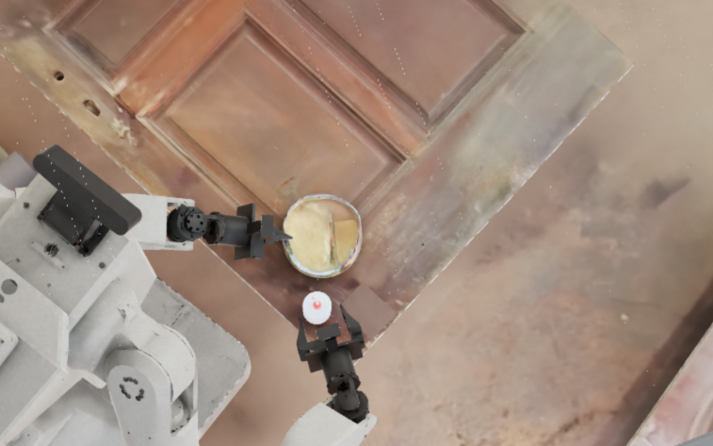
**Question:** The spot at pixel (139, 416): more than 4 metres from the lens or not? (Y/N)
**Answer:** N

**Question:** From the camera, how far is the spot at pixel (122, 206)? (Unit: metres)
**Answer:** about 2.88 metres

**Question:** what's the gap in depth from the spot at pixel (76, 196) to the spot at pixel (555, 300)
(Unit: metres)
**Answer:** about 1.67 metres

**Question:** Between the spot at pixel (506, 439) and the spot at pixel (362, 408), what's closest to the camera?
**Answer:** the spot at pixel (362, 408)

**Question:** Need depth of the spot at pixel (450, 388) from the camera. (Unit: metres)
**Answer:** about 4.50 metres

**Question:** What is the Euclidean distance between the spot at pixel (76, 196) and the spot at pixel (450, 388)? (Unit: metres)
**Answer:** about 1.79 metres

